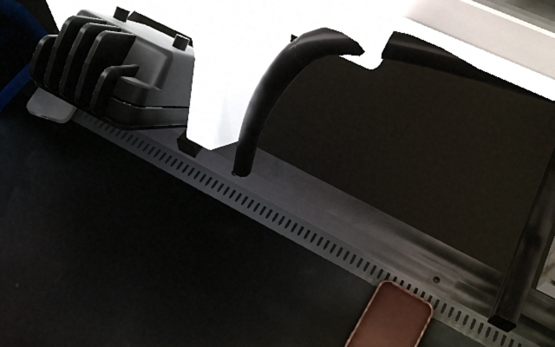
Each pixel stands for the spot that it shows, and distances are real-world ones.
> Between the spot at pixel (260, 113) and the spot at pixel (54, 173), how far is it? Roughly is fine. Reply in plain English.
About 0.83 meters, straight-line.
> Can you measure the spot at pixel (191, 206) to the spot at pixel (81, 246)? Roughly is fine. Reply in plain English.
That's roughly 0.17 meters.
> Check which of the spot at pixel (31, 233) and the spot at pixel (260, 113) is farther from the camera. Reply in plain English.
I think the spot at pixel (31, 233).
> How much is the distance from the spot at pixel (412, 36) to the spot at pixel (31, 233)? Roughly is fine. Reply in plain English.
Close to 0.83 meters.
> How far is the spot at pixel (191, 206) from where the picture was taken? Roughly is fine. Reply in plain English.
Roughly 0.87 meters from the viewpoint.
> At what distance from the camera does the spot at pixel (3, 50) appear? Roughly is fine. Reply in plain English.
Roughly 0.92 meters from the viewpoint.
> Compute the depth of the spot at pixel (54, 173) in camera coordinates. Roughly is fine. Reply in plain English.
That's 0.89 meters.
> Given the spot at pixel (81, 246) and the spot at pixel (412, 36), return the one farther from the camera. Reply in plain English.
I'd go with the spot at pixel (81, 246).
